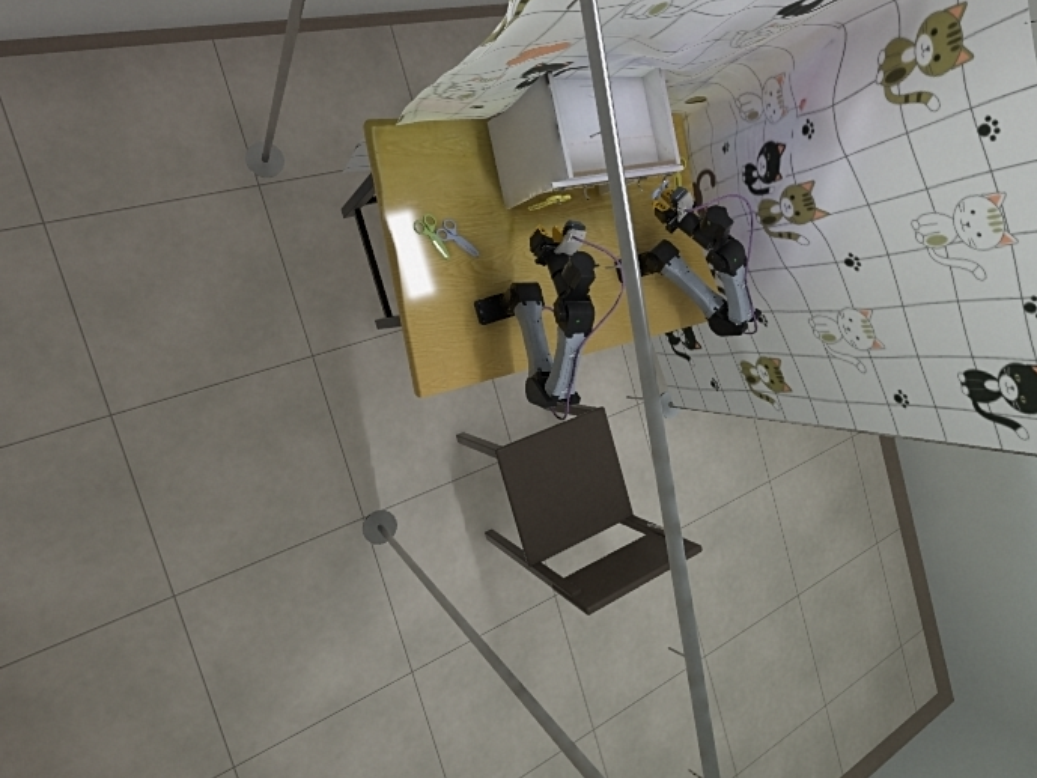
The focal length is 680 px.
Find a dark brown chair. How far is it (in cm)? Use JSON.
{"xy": [574, 461], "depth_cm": 227.8}
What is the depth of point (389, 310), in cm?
227.7
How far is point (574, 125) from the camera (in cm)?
162.4
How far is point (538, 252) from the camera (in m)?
1.562
